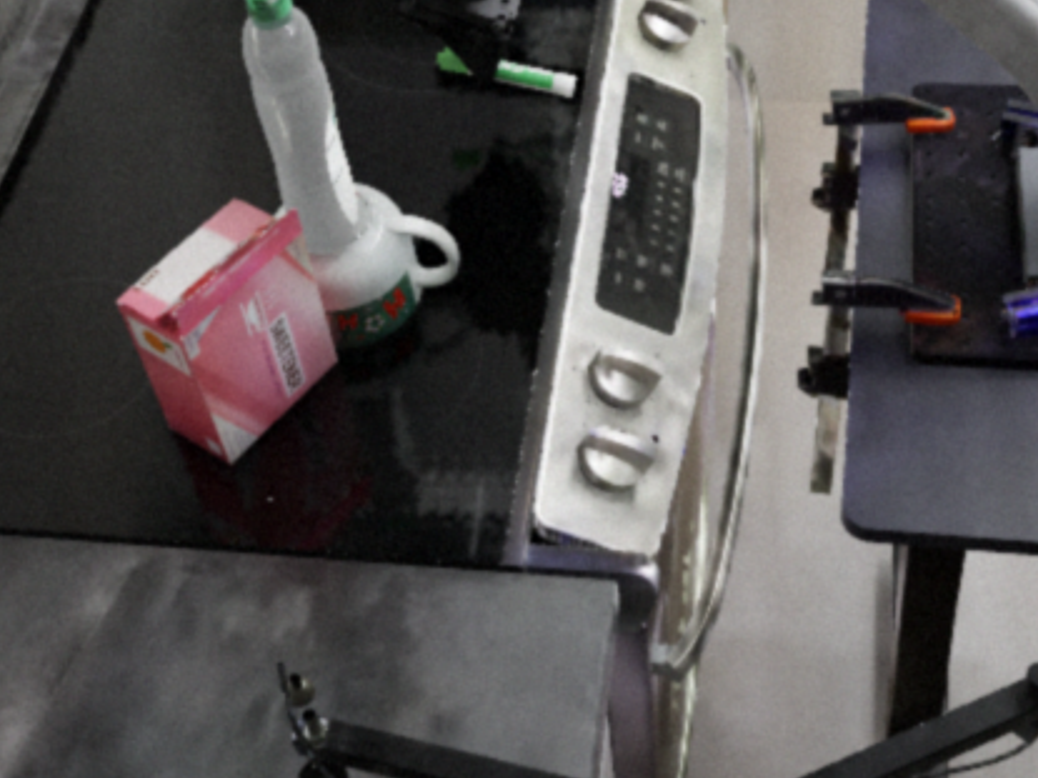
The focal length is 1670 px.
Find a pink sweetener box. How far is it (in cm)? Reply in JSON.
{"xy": [248, 331], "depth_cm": 120.6}
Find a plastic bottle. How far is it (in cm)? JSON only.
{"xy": [308, 113], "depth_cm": 117.0}
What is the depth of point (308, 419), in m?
1.282
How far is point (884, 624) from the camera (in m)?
2.153
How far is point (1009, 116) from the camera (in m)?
1.362
